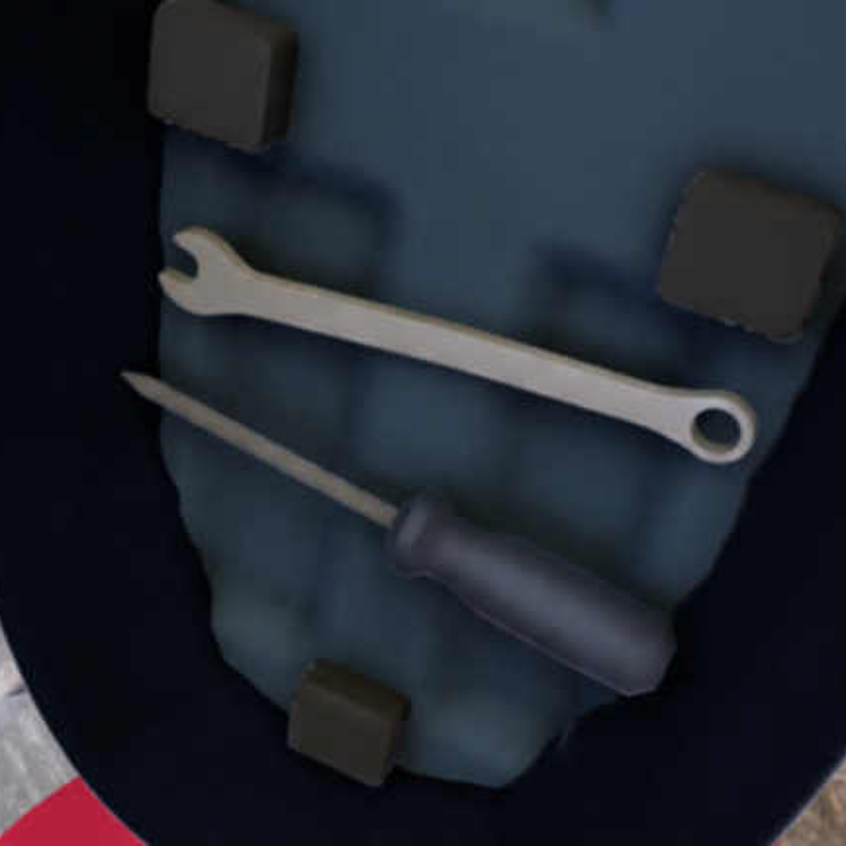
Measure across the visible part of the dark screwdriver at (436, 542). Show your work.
True span ≈ 15.1 cm
Endpoints: (121, 373), (667, 667)
Apparent span = √((667 - 121)² + (667 - 373)²) = 620 px
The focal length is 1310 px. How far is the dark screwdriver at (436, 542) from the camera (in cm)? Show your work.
Depth = focal length × true span / apparent span = 1310 × 15.1 / 620 = 31.9 cm
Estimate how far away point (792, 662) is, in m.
0.275
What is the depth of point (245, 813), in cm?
37.1
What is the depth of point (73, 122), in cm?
30.0
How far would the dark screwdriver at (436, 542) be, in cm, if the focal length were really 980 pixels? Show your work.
Depth = focal length × true span / apparent span = 980 × 15.1 / 620 = 23.9 cm
